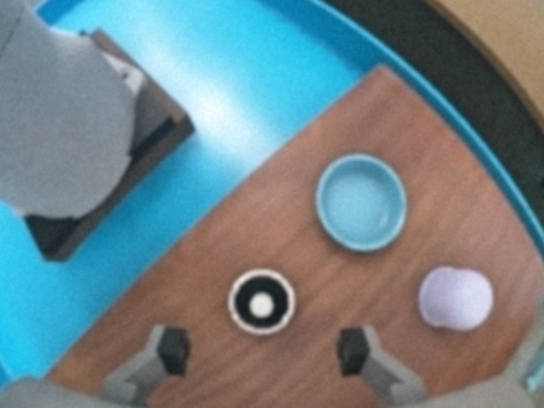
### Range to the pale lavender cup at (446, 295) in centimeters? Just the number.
17.0

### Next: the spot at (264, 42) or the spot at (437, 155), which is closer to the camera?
spot at (437, 155)

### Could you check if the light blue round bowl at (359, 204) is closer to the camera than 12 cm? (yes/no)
No.

